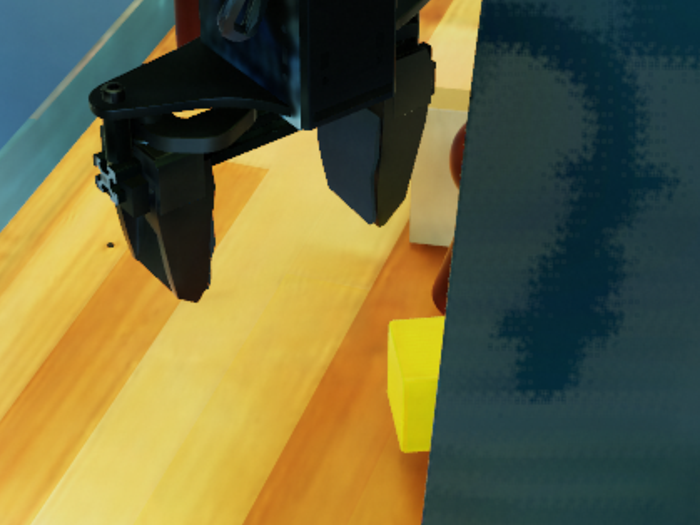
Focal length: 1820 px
> Find the distance between pixel (393, 338) and the camera. In millimeters, please.
541
> Range to pixel (146, 393)? In millimeters, please.
588
> Depth to pixel (343, 275), please. In millimeters, please.
641
